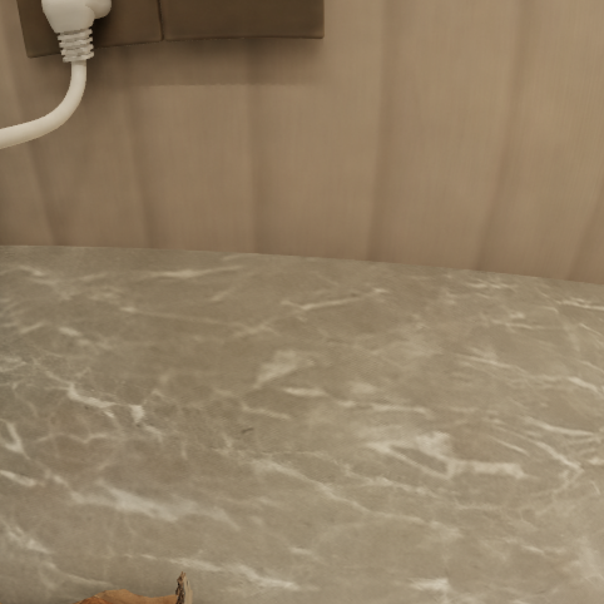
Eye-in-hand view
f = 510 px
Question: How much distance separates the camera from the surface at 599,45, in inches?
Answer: 9.3

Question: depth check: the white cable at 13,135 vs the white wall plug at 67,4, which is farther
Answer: white wall plug

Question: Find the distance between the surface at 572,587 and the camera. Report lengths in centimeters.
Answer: 16.2

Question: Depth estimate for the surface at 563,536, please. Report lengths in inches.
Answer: 7.1

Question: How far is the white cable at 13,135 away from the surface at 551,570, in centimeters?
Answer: 28.0

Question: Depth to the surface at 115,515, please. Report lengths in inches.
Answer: 7.0

